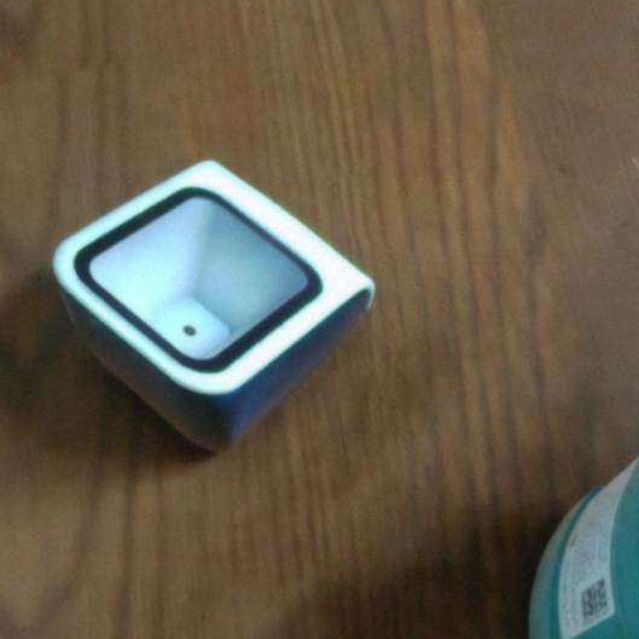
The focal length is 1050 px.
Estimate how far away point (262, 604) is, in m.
0.418
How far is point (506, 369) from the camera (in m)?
0.463
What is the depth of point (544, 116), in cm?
52.6
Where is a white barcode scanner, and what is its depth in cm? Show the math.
Location: (277, 305)
Opposite edges: (111, 211), (304, 381)
Size in pixels = √((304 − 111)² + (381 − 211)²) = 257 px
True size ≈ 10.5 cm
Depth = focal length × true size / size in pixels = 1050 × 10.5 / 257 = 42.9 cm
